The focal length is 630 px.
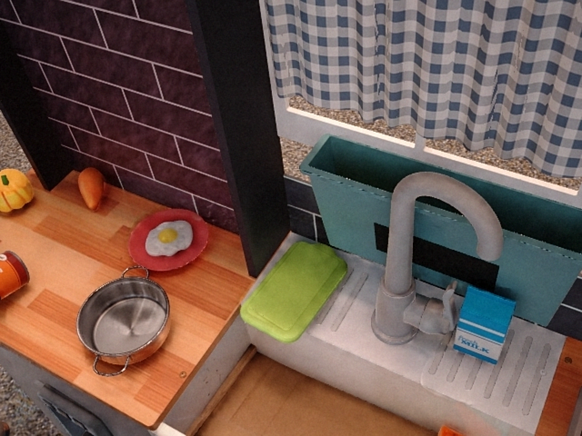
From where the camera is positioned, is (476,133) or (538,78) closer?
(538,78)

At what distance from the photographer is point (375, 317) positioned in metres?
0.661

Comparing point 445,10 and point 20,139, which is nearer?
point 445,10

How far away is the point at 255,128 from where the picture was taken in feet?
1.968

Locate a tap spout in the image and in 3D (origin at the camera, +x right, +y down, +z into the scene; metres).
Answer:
(440, 187), at (0.111, -0.023, 0.469)

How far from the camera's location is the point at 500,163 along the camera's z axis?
5.044 feet

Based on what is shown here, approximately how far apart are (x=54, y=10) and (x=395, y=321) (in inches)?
18.05

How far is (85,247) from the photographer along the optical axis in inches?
30.37

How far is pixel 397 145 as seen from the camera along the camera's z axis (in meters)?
0.569

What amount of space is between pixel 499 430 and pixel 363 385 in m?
0.148

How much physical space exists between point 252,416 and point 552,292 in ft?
1.191

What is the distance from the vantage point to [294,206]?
719 mm

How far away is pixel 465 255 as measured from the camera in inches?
22.15

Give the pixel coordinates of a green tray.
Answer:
(296, 272)

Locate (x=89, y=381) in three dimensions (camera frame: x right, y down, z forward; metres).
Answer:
(-0.207, 0.168, 0.650)

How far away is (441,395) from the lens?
612 mm

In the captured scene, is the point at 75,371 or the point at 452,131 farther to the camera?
the point at 75,371

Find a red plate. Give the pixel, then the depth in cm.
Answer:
[197, 228], 76.3 cm

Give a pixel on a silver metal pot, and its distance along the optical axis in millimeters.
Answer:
(136,331), 682 millimeters

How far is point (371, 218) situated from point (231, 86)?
177mm

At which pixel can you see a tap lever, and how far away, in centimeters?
[443, 322], 59.8 centimeters

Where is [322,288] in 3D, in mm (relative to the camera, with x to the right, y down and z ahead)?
(34, 77, 688)
